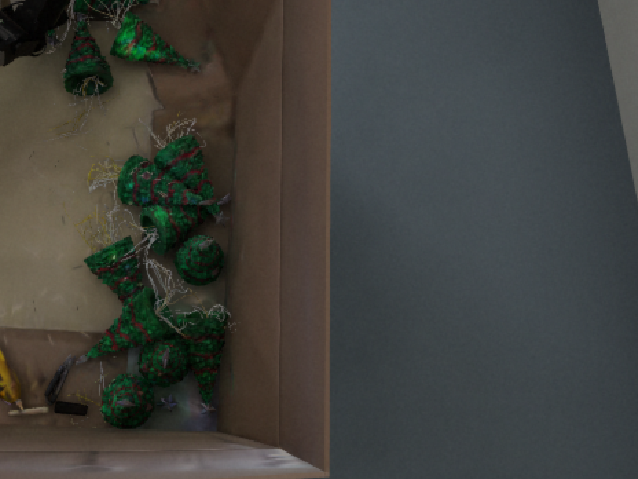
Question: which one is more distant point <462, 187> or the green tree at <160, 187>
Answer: point <462, 187>

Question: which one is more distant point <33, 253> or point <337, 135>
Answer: point <337, 135>

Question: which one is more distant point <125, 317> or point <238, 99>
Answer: point <238, 99>

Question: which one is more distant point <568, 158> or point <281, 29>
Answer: point <568, 158>

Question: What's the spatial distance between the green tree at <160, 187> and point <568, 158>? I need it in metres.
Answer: 1.71 m

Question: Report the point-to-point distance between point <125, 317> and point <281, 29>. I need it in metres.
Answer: 0.60 m

